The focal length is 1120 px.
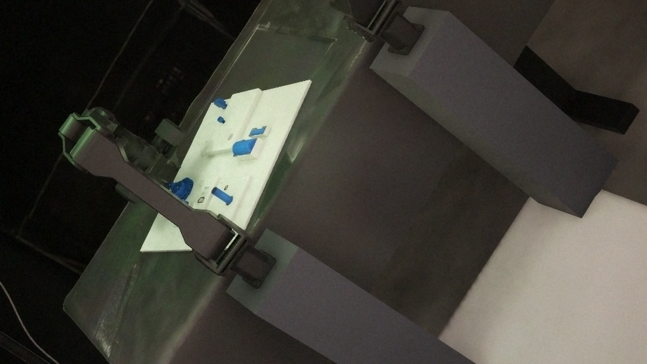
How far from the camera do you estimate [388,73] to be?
2.060 meters

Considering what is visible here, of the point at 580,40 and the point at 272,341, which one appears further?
the point at 580,40

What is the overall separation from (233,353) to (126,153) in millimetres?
462

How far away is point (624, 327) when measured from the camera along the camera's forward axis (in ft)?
6.609

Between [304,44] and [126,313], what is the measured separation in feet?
2.225

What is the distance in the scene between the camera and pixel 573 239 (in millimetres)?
2231

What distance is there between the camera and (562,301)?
85.18 inches

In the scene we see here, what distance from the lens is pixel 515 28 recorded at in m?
2.278

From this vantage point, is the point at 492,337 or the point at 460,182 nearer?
the point at 492,337

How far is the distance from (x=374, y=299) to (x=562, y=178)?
1.511ft

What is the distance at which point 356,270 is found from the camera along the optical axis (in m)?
2.224

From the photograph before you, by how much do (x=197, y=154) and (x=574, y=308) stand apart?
2.893 ft

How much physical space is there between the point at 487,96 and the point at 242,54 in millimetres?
720

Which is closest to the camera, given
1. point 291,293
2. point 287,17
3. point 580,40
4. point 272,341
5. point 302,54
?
point 291,293

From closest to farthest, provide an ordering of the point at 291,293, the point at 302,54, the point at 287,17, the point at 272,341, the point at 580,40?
1. the point at 291,293
2. the point at 272,341
3. the point at 302,54
4. the point at 287,17
5. the point at 580,40

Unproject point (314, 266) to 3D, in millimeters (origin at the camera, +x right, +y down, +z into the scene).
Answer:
(-16, 150, 1982)

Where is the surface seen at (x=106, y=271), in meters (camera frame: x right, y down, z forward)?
(-0.490, 0.202, 2.513)

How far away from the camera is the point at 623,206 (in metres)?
2.176

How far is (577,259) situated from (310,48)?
69.5 centimetres

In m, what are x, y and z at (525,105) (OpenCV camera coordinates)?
(0.382, -0.145, 2.122)

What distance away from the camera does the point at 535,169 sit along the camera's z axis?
2.165 metres

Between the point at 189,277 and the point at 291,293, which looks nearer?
the point at 291,293

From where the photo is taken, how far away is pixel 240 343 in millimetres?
2145
